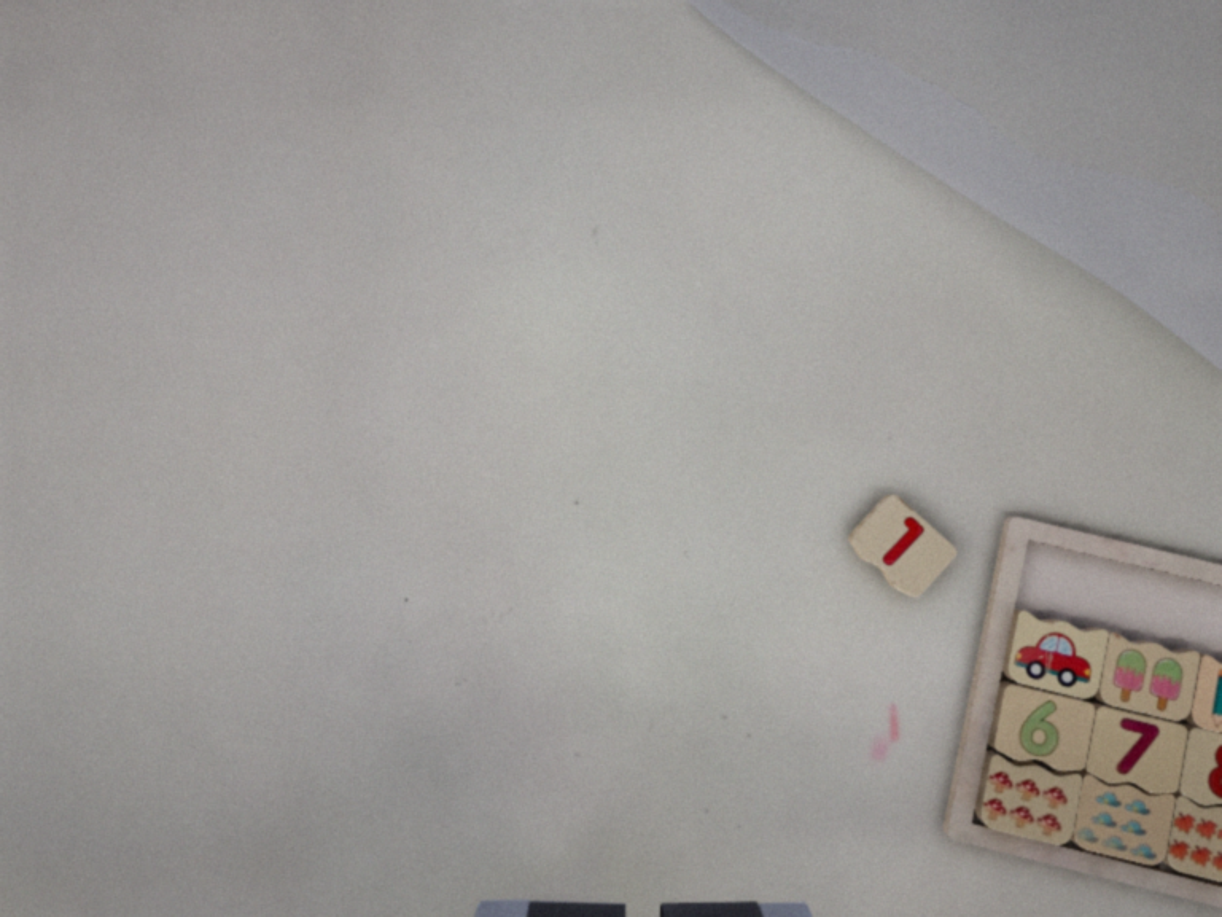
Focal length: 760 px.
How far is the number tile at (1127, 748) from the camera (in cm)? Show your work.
Actual size: about 3.6 cm
Edge pixels: (1090, 740), (1182, 761)
Apparent size = sqrt((1182 - 1090)^2 + (761 - 740)^2) = 94 px
Distance from the camera = focal length * actual size / apparent size = 760 * 3.6 / 94 = 29.1 cm
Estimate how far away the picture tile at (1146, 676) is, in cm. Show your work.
Actual size: about 3.6 cm
Edge pixels: (1102, 666), (1194, 688)
Apparent size = sqrt((1194 - 1102)^2 + (688 - 666)^2) = 95 px
Distance from the camera = focal length * actual size / apparent size = 760 * 3.6 / 95 = 28.8 cm
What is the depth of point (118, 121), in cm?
33.6
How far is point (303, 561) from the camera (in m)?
0.318
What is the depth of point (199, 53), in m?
0.337
